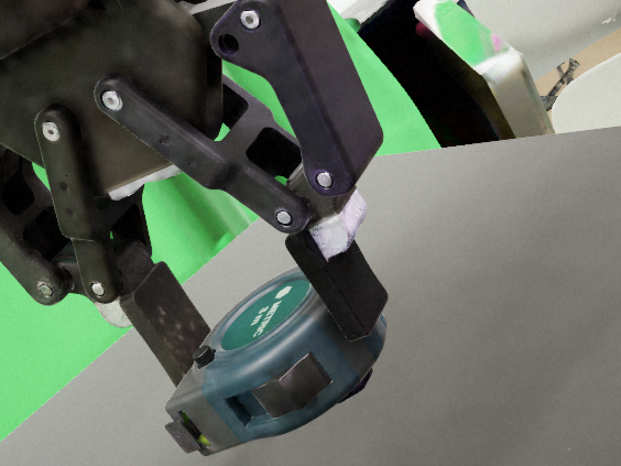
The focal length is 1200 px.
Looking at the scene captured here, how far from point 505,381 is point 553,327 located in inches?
1.26

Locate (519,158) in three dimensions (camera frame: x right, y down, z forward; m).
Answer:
(0.113, -0.041, 0.647)

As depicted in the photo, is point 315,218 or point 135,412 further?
point 135,412

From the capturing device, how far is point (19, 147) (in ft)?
1.170

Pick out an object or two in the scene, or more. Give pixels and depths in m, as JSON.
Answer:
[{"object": "tape measure", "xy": [298, 342], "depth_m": 0.349}]

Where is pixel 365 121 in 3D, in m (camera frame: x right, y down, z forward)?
(0.015, -0.030, 0.327)

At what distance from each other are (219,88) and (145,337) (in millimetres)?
89

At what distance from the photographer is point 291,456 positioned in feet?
1.656

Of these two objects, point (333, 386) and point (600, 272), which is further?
point (600, 272)

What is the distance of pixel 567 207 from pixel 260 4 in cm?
29.5

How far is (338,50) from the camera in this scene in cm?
32.2

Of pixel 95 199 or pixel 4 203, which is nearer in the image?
pixel 95 199

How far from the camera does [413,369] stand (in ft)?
1.668

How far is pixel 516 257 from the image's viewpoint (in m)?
0.544

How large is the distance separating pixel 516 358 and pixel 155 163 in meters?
0.190

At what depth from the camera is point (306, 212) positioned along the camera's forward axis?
0.331 m

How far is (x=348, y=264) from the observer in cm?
35.1

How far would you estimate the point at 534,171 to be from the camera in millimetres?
619
